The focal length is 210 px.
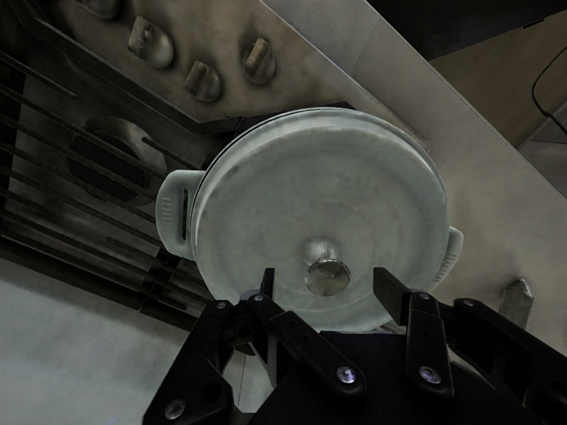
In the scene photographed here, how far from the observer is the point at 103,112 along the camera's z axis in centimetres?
30.4

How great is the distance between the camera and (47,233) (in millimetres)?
314

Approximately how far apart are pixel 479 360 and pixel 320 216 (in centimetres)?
12.2

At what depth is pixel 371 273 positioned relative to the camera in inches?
8.12

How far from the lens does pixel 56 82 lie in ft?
0.946

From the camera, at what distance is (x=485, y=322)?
0.309ft

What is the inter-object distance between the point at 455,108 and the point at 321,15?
0.223 meters

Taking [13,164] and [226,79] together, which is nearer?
[226,79]

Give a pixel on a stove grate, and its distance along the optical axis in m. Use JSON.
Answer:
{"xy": [23, 17], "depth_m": 0.215}

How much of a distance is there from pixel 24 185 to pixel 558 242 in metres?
0.952

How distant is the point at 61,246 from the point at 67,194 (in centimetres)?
10.2

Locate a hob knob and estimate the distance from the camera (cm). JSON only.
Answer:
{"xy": [258, 53], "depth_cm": 22.8}

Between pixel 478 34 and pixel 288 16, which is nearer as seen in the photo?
pixel 288 16

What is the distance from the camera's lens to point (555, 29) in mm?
1021

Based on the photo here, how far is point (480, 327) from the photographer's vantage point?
10.4 cm

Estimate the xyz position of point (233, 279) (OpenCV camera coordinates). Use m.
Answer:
(-0.048, 0.065, 0.204)

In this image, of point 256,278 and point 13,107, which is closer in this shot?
point 256,278

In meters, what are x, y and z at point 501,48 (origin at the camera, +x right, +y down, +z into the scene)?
(1.092, -0.820, 1.048)

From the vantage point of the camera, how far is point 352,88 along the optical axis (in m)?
0.281
